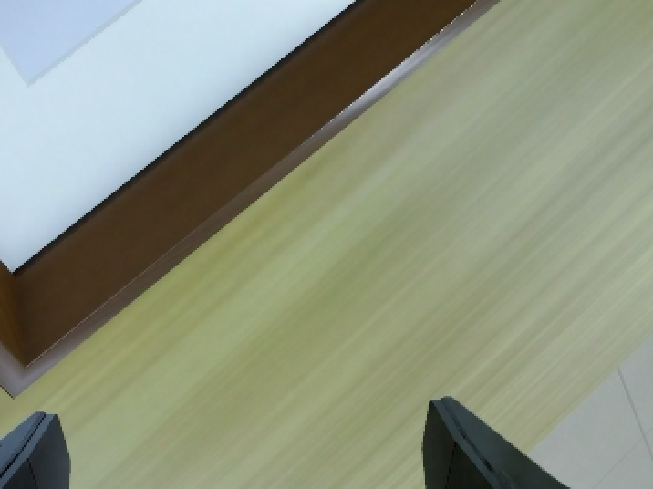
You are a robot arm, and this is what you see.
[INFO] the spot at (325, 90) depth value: 31.2 centimeters
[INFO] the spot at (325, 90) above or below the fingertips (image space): Above
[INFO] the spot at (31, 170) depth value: 28.1 centimeters
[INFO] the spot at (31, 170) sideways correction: 5.2 centimeters to the left
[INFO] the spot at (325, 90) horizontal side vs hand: Right
